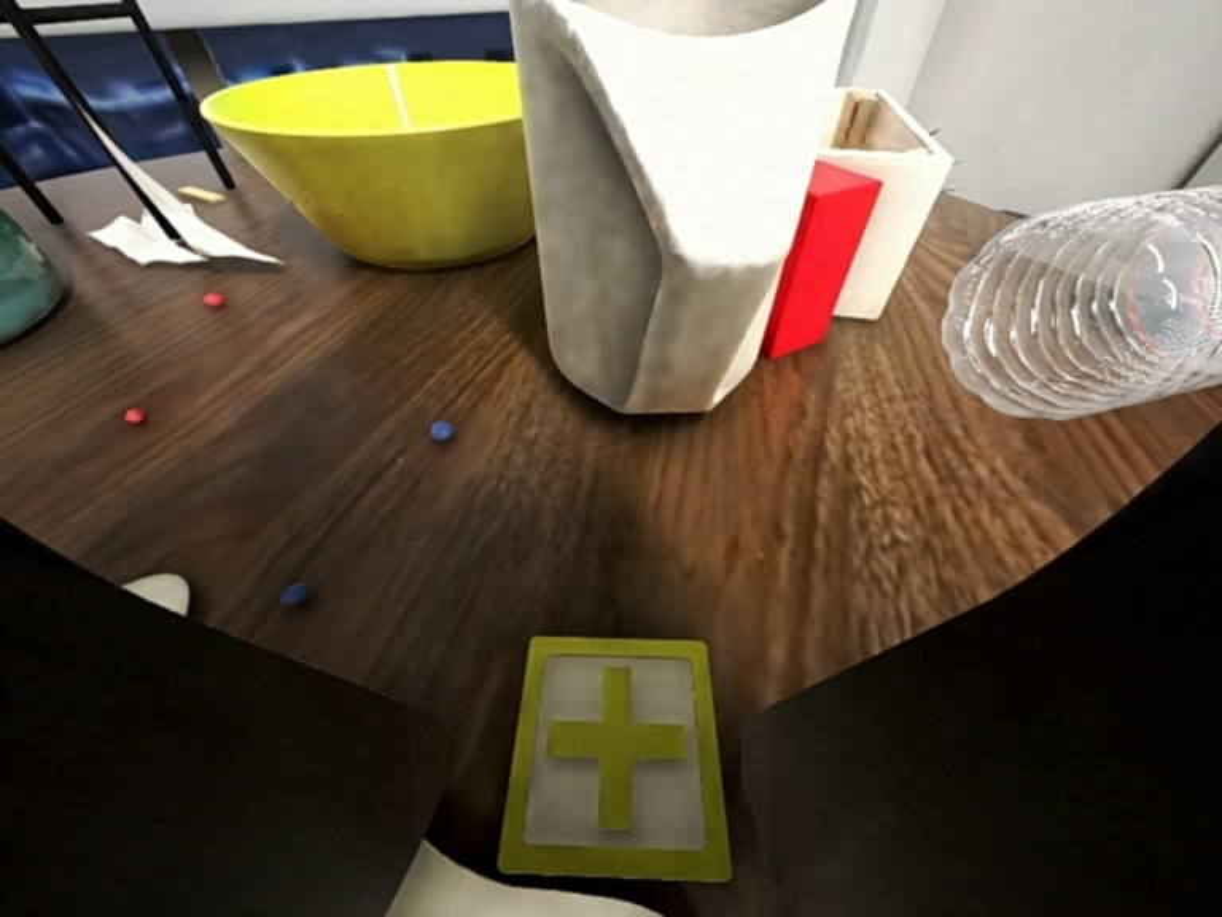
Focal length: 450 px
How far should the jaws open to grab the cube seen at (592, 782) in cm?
2.9 cm

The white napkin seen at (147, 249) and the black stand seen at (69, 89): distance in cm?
6.7 cm

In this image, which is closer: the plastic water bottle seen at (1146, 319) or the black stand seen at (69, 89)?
The plastic water bottle

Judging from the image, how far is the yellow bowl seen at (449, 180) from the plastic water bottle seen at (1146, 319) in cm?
22.8 cm

